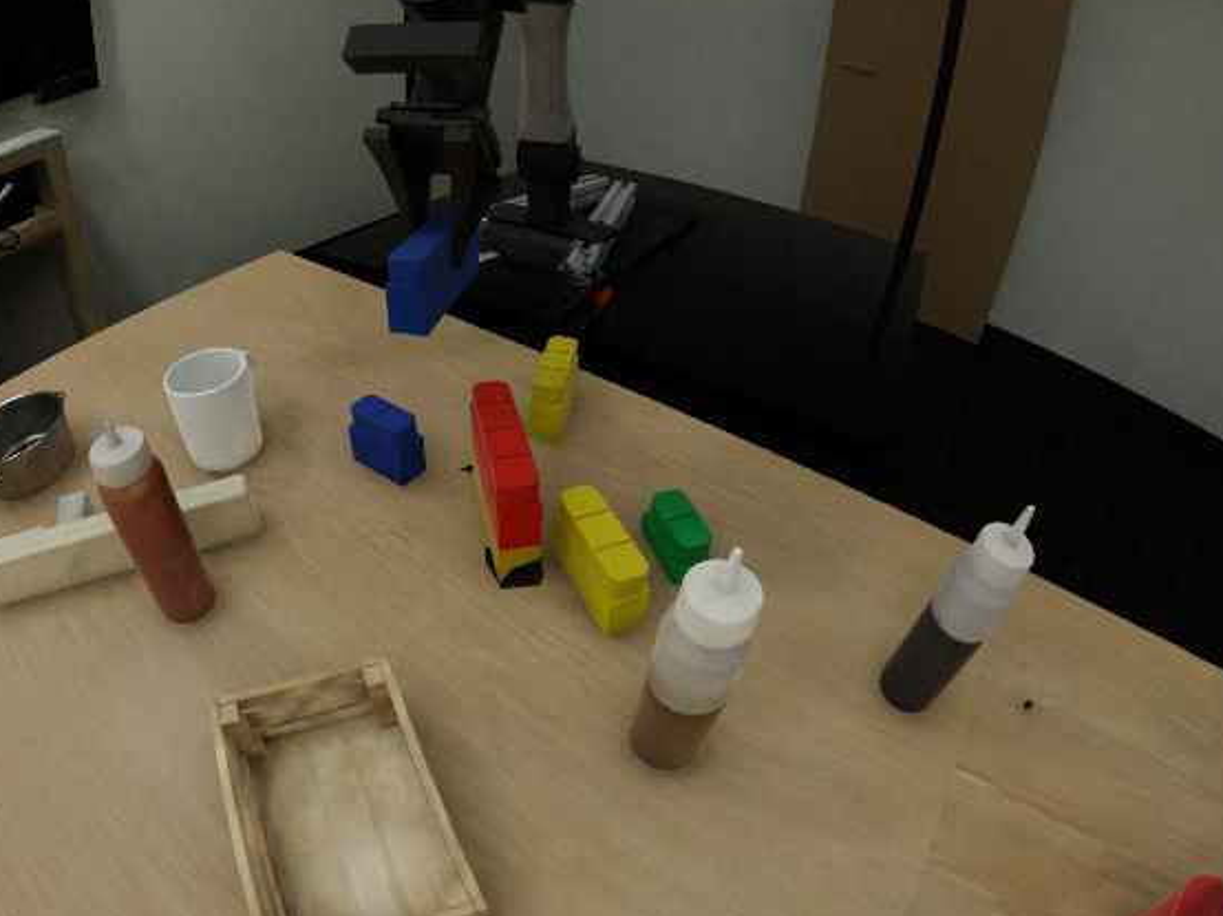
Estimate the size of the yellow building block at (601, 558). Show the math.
Real span ≈ 10.9 cm
Edges: (563, 491), (640, 624)
Span in the image = √((640 - 563)² + (624 - 491)²) = 154 px
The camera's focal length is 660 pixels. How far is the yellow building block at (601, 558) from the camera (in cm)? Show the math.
Distance from the camera = focal length × real span / span in the image = 660 × 10.9 / 154 = 46.7 cm
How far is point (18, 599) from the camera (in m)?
0.412
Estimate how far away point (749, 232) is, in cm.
112.2
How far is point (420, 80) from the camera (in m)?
0.433
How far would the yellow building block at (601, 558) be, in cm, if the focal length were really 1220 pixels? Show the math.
Distance from the camera = focal length × real span / span in the image = 1220 × 10.9 / 154 = 86.4 cm
